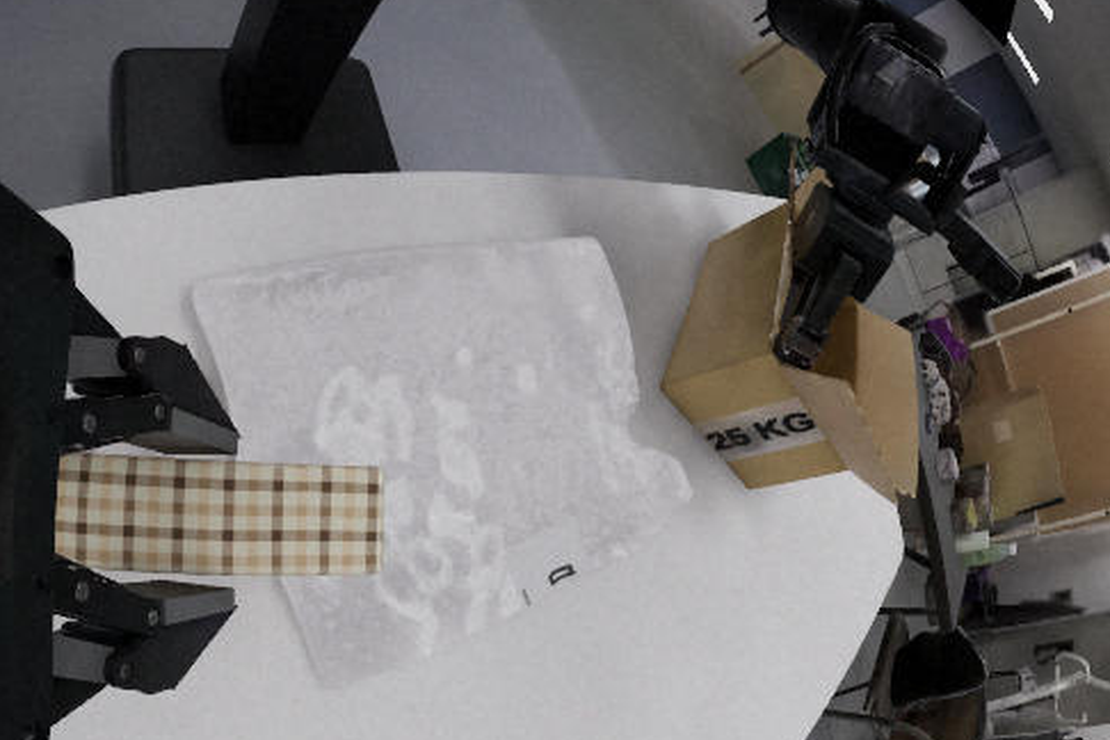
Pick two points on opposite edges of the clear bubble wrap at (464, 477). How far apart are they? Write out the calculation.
True size ≈ 21.1 cm
Opposite edges: (381, 249), (514, 614)
Size in pixels = √((514 - 381)² + (614 - 249)²) = 388 px
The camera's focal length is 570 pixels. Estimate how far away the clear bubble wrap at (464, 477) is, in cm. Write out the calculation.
Distance from the camera = focal length × true size / size in pixels = 570 × 21.1 / 388 = 31.0 cm
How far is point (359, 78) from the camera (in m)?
1.090
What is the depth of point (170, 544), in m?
0.134
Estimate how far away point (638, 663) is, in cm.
35.1
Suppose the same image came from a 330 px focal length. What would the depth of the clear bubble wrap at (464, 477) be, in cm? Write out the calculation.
Distance from the camera = focal length × true size / size in pixels = 330 × 21.1 / 388 = 17.9 cm
